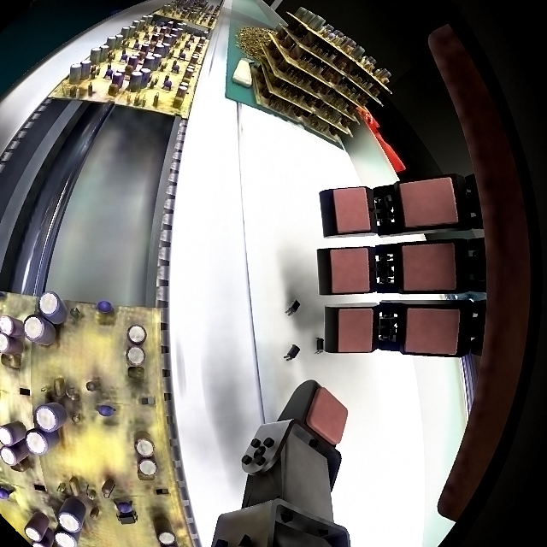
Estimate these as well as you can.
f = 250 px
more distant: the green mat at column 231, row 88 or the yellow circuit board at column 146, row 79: The green mat
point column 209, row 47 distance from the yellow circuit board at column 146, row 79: 22.3 centimetres
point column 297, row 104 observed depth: 26.6 centimetres
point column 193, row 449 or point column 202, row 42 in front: Point column 193, row 449
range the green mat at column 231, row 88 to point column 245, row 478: 37.9 centimetres
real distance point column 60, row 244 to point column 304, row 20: 40.4 centimetres
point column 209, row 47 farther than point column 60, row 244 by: 8.6 centimetres
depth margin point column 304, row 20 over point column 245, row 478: 9.8 centimetres
